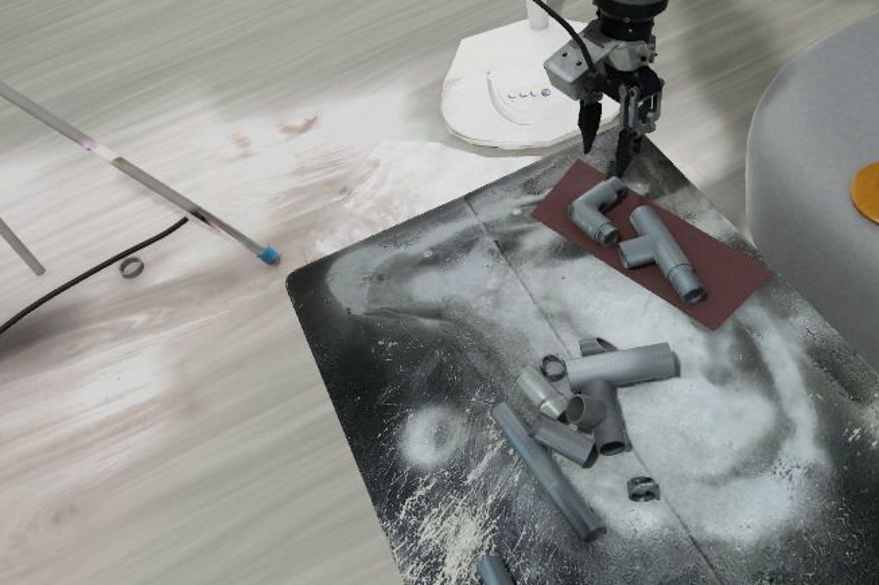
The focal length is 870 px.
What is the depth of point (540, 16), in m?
1.59
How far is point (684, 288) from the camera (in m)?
0.85
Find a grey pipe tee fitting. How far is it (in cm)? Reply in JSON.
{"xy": [592, 406], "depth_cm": 76.7}
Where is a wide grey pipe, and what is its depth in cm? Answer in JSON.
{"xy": [638, 362], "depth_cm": 80.2}
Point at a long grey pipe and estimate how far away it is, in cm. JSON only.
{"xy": [501, 582], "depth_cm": 69.7}
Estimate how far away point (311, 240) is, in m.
1.38
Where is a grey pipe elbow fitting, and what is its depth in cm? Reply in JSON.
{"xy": [591, 217], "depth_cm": 93.2}
